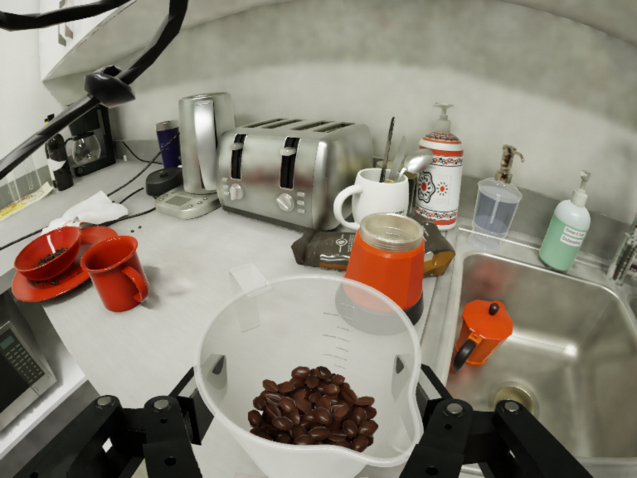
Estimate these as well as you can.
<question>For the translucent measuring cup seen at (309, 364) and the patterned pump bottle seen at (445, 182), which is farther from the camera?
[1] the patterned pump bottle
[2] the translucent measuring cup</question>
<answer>[1]</answer>
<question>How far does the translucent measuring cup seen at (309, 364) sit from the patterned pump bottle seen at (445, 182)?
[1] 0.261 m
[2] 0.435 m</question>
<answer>[2]</answer>
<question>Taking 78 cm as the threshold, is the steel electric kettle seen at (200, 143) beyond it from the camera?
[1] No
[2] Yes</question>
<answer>[1]</answer>
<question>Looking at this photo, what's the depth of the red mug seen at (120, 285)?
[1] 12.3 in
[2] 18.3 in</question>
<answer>[1]</answer>
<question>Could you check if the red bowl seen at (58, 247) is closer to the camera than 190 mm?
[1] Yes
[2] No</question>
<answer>[2]</answer>
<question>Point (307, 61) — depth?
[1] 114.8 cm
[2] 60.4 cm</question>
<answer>[2]</answer>
